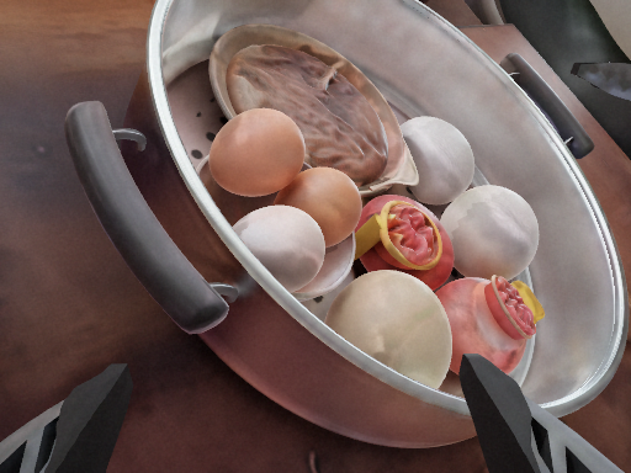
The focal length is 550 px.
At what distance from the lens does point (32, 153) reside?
303mm

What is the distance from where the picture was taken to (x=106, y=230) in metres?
0.21

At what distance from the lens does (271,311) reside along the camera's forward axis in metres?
0.24

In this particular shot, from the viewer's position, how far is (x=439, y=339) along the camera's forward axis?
0.983ft

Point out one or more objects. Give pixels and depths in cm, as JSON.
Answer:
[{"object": "brown egg", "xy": [271, 139], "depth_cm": 28.6}]

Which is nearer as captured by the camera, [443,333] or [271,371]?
[271,371]

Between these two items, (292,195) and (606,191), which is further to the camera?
(606,191)

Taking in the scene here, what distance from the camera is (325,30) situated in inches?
18.65

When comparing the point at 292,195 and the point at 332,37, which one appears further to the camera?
the point at 332,37

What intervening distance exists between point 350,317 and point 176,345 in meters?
0.09

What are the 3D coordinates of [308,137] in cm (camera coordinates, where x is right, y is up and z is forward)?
(-0.5, 6.8, 37.5)

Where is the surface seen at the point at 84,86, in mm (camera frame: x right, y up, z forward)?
(-145, 94, 346)

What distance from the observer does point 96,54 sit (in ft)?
1.20

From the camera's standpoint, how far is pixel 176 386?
275 mm

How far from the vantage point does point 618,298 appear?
0.37 meters

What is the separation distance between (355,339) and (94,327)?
0.435 feet

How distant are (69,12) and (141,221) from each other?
0.808ft

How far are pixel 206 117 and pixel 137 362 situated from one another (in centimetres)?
18.4
